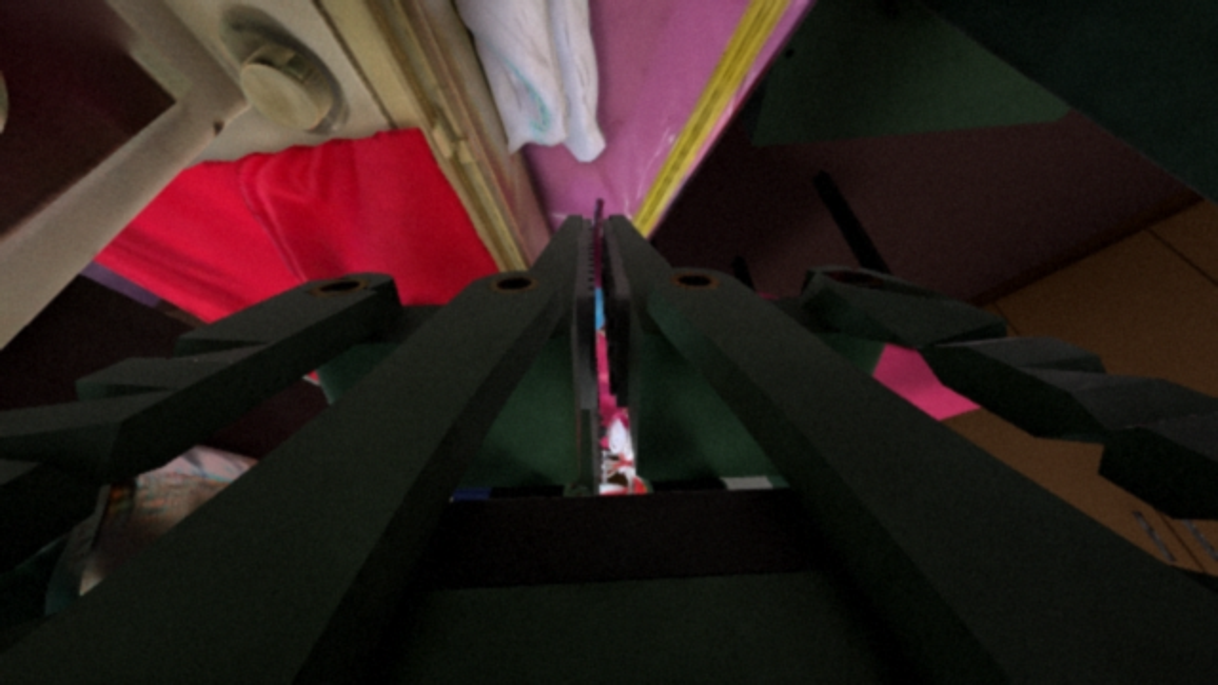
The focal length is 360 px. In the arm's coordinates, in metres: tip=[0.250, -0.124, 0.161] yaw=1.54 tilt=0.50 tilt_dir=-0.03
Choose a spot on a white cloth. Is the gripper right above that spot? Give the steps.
White cloth: pixel (514, 48)
Going straight down, the gripper lands at: (589, 63)
Offset right in the picture ≈ -0.034 m
Offset up in the picture ≈ 0.013 m
Picture right, in the arm's axes = (cos(yaw), sin(yaw)) = (cos(1.54), sin(1.54)) = (0.031, 1.000)
Picture up, in the arm's axes = (-sin(yaw), cos(yaw)) = (-1.000, 0.031)
Move = offset right · picture right + offset up · picture up = -0.034 · (0.031, 1.000) + 0.013 · (-1.000, 0.031) = (-0.014, -0.034) m
Target = tip + move = (0.250, -0.124) + (-0.014, -0.034) = (0.236, -0.158) m
Length of the move = √((-0.014)² + (-0.034)²) = 0.037 m
Lined up (within 0.02 m)? 0.037 ≥ 0.02, so no
